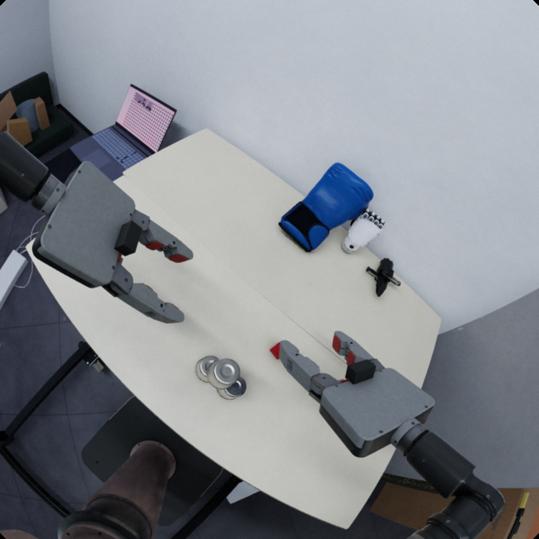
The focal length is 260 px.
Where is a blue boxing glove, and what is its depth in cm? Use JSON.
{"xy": [346, 198], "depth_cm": 69.4}
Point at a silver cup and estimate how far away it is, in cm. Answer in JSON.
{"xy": [217, 373], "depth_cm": 40.5}
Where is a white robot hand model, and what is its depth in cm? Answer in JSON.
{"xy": [360, 233], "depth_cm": 75.4}
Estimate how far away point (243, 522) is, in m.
0.893
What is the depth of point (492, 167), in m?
0.448
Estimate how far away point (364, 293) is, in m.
0.782
